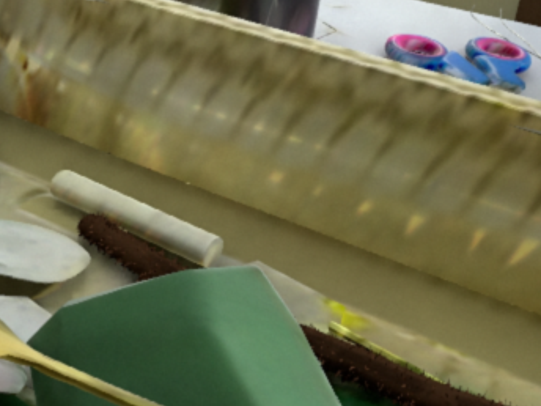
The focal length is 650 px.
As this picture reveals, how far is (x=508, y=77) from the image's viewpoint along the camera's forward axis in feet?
0.985

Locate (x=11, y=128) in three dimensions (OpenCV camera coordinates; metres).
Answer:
(-0.090, -0.027, 0.240)

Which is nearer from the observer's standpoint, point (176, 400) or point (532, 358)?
point (176, 400)

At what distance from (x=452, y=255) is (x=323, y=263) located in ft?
0.119

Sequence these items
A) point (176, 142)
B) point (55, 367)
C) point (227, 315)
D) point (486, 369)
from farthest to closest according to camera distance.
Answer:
1. point (176, 142)
2. point (486, 369)
3. point (227, 315)
4. point (55, 367)

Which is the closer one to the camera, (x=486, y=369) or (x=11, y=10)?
(x=486, y=369)

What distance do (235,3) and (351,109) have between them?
0.246ft

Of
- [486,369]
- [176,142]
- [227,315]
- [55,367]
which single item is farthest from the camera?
[176,142]

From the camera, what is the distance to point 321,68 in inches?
6.54

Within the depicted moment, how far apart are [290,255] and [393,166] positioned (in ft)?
0.134

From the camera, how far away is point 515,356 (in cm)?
15.7

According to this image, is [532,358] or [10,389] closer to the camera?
[10,389]

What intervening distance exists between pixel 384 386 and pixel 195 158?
0.311 feet

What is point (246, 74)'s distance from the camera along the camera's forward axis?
17.9 cm

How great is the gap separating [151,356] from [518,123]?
9.6 cm

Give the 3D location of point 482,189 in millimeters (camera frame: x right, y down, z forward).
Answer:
(53, -3, 158)

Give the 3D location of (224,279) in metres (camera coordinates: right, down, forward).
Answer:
(-0.008, 0.014, 0.126)

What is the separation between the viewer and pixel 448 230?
16.8cm

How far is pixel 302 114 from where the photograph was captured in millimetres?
176

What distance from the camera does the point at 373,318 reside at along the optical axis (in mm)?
167

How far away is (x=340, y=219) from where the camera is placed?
0.186 metres

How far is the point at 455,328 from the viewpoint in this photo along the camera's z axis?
16.5 centimetres

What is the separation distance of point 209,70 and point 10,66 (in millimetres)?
86
